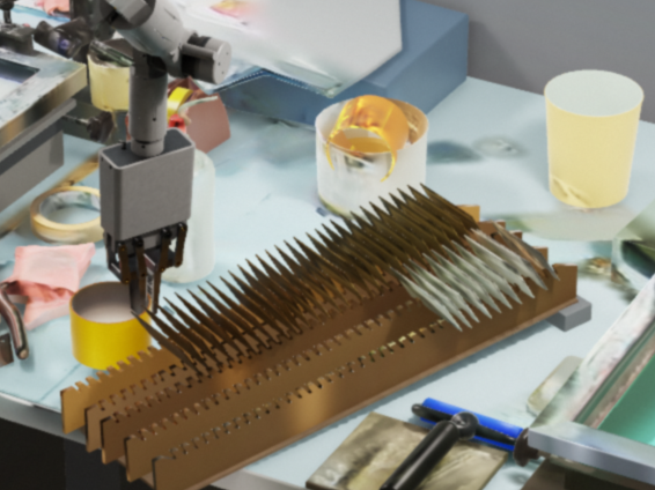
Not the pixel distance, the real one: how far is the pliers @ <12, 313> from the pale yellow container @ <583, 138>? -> 0.71 meters.
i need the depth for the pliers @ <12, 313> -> 3.52 meters.
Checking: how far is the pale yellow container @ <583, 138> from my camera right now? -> 3.72 meters.
